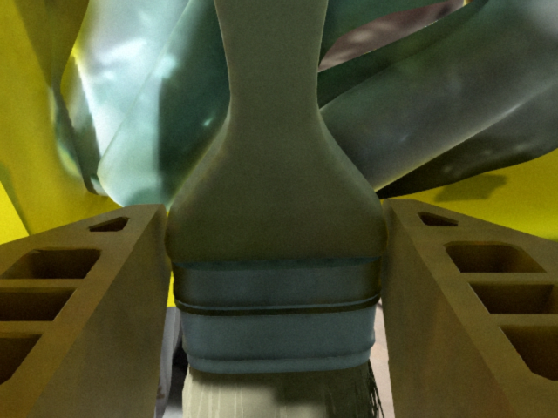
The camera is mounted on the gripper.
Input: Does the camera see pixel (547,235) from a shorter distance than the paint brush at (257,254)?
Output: No.
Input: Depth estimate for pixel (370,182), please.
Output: The z-distance from the camera to pixel (370,182) is 12.8 cm.
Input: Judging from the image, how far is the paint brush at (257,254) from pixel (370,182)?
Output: The direct distance between the paint brush at (257,254) and pixel (370,182) works out to 3.1 cm.
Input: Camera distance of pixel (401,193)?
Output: The depth of pixel (401,193) is 13.8 cm.
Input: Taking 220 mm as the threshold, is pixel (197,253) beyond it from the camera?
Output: No.
